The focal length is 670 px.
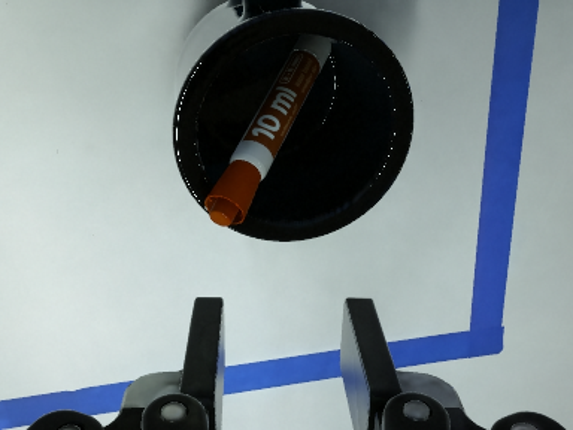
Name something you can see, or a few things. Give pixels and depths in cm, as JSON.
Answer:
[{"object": "marker", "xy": [312, 47], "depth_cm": 33.0}]

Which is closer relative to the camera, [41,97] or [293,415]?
[41,97]

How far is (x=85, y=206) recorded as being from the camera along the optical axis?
0.376 metres

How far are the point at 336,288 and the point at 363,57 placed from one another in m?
0.191

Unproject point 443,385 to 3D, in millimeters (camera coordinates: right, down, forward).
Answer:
(33, 36, 142)

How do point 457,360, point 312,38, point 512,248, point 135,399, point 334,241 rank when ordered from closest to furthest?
point 135,399
point 312,38
point 334,241
point 512,248
point 457,360

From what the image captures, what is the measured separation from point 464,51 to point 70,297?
271 mm

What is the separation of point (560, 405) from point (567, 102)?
24.1 cm

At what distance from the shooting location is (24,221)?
372mm

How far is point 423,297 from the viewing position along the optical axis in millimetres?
450

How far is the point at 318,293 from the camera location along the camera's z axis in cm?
43.2

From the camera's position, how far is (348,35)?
27.1cm

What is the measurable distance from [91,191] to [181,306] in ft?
0.308

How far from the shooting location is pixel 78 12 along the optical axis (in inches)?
13.06

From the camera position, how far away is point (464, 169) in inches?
16.35

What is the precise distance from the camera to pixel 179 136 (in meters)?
0.274

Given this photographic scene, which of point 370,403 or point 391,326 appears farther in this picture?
point 391,326

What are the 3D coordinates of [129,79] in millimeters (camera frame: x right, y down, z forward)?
(-83, -72, 351)
